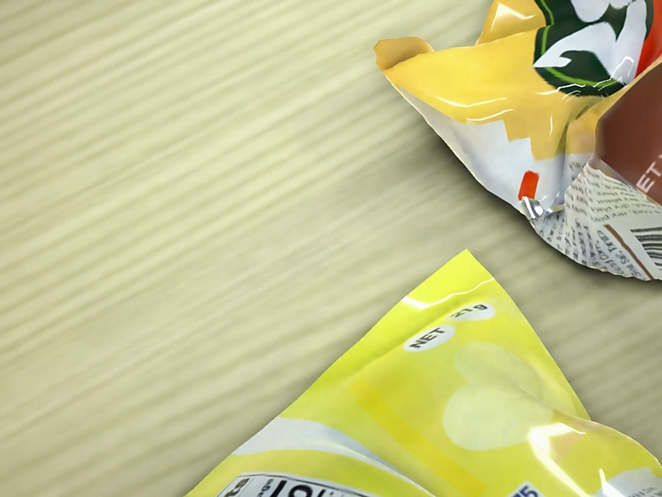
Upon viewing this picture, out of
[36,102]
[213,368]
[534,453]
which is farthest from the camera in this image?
[36,102]

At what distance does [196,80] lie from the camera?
0.661 meters

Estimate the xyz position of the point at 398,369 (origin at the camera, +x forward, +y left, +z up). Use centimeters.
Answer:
(57.6, -1.3, -2.3)

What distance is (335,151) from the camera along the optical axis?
2.119 ft

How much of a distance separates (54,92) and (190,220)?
49mm

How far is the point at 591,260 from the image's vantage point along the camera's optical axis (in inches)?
24.13

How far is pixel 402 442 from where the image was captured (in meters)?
0.559

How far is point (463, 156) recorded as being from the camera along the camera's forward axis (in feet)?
2.056

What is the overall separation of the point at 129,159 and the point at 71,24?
4.3 cm

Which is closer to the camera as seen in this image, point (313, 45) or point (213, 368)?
point (213, 368)

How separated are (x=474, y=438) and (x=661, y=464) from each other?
2.13 inches

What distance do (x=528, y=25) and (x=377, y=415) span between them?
0.115 m

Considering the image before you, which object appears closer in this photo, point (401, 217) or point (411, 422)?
point (411, 422)

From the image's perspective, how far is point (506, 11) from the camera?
648 mm

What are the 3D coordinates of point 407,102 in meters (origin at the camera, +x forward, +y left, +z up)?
(0.654, -0.017, 0.031)

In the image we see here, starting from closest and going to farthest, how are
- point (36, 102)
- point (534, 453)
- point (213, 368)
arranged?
point (534, 453), point (213, 368), point (36, 102)

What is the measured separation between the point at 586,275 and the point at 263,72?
9.0cm

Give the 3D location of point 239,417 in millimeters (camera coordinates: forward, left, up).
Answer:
(603, 18, -33)

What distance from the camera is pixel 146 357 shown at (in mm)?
614

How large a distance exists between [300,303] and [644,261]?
7.1 centimetres

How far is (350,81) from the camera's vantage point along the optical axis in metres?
0.659

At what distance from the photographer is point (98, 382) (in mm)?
610

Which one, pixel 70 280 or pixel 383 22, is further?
pixel 383 22
